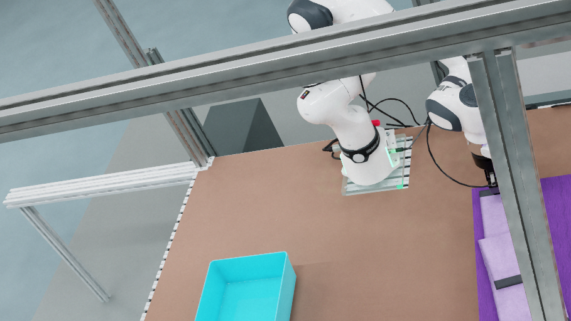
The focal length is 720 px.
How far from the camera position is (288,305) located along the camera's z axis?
195.4 cm

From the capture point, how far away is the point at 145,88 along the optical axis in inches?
30.45

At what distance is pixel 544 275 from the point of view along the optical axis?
86.6 centimetres

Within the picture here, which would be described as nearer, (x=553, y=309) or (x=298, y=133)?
(x=553, y=309)

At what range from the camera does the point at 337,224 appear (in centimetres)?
214.7

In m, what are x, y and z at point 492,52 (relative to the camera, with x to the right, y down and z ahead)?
(0.192, -0.100, 0.668)

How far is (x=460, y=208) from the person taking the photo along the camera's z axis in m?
2.020

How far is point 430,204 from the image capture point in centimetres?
207.1

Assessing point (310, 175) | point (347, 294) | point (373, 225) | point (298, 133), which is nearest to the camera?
point (347, 294)

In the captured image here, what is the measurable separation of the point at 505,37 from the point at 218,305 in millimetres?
1559

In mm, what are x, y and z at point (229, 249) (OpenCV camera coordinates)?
(-174, 279, 2236)

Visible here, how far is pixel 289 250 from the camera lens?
2.142 metres

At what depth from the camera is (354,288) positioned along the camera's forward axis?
195.3cm

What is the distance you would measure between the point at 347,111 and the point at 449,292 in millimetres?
562

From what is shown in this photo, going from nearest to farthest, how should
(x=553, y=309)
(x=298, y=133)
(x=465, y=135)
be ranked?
(x=553, y=309) → (x=465, y=135) → (x=298, y=133)

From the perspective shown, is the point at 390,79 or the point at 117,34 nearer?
the point at 117,34

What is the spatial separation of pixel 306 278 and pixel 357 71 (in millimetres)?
1397

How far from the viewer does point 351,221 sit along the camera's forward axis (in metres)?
2.134

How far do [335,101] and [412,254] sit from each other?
1.535 feet

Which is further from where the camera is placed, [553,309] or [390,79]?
[390,79]

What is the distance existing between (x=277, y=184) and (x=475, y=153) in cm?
80.3

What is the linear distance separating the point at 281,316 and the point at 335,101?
1.960 feet

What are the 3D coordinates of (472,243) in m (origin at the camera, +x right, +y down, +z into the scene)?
(0.496, 0.222, 1.918)
